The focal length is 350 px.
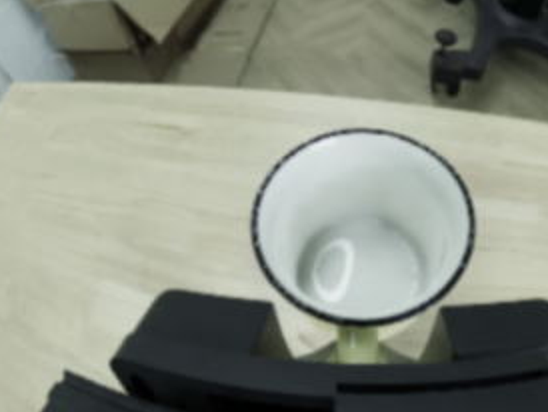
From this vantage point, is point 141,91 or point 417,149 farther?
point 141,91

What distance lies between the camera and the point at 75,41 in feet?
4.448

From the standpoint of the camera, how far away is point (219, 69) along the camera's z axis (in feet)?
4.838

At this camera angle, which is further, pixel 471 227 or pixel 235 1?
pixel 235 1

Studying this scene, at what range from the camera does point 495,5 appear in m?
1.046

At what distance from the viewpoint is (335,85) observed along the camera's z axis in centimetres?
132.7

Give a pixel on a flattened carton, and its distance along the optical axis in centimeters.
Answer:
[203,59], 152.9 centimeters

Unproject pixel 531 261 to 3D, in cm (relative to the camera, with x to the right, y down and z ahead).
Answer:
(24.1, 6.2, 27.4)

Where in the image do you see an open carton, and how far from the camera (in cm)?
(111, 5), 108.2 cm

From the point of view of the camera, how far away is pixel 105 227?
383mm

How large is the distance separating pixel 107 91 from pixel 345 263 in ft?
1.524

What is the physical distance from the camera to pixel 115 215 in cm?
38.8

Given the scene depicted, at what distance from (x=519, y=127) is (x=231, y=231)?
0.351 meters

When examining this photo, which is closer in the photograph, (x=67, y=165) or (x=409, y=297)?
(x=409, y=297)

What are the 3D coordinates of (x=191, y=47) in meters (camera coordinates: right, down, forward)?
(-0.440, -0.751, 1.592)

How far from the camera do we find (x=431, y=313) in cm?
27.9

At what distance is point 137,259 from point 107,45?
132.3cm

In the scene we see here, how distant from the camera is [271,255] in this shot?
147 millimetres

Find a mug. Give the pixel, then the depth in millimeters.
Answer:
[361,237], 219 millimeters

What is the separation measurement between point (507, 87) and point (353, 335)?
1.499 m
